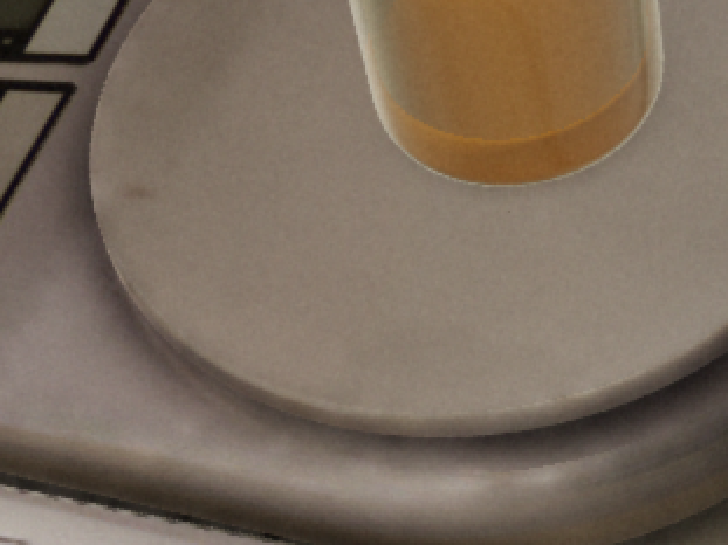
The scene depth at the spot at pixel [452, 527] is 40.8 cm.
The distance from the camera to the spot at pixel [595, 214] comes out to 42.2 cm.
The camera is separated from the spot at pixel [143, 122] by 45.5 cm.
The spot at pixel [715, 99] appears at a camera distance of 43.4 cm.
